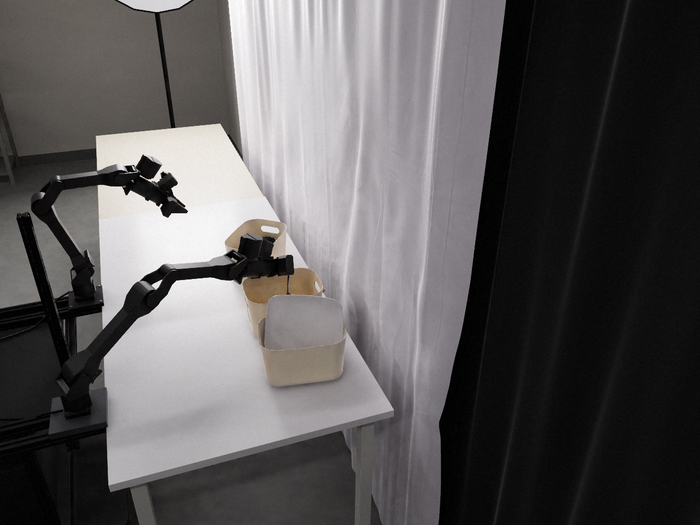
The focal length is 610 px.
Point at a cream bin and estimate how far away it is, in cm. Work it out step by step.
Position in the image: (322, 367)
Endpoints: (260, 350), (343, 355)
Size in pixels = √((343 − 260)² + (355 − 350)²) = 83 px
Actual size ≈ 23.9 cm
Depth = focal length × actual size ÷ size in pixels = 610 × 23.9 ÷ 83 = 175.7 cm
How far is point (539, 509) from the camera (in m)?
1.325
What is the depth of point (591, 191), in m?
0.981
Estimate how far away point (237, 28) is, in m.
3.247
